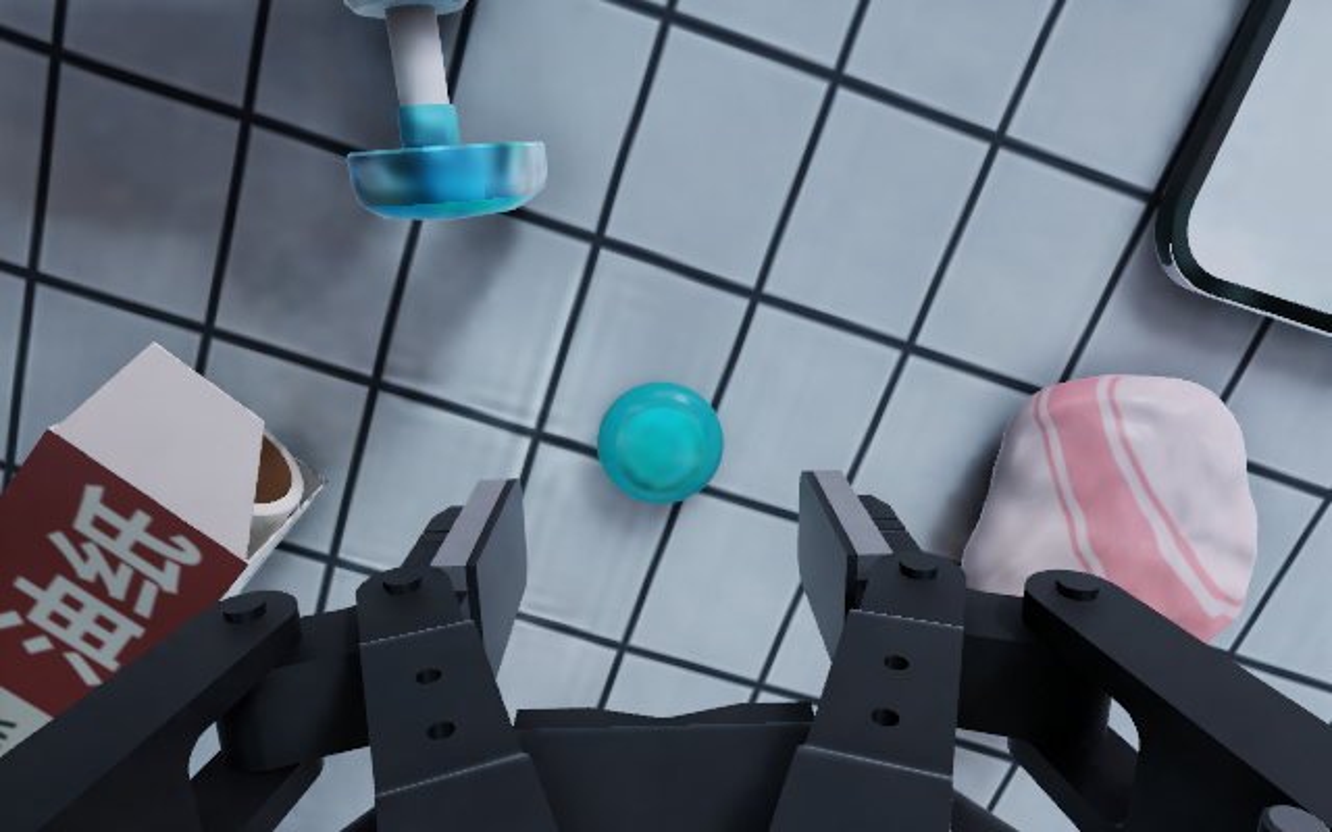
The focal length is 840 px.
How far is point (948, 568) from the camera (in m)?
0.11
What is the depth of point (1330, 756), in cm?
7.6
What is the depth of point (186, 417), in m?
0.15
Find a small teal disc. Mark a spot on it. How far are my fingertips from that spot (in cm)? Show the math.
Where the fingertips would meet: pixel (661, 530), depth ≈ 15.4 cm
Small teal disc: pixel (648, 421), depth ≈ 18.8 cm
Forward = object depth − fingertip depth = 18.8 − 15.4 = 3.4 cm
Right of the fingertips ≈ -0.3 cm
Down from the fingertips ≈ -2.0 cm
Total distance = √(forward² + right² + down²) = √(3.4² + (-0.3)² + (-2.0)²) = 4.0 cm
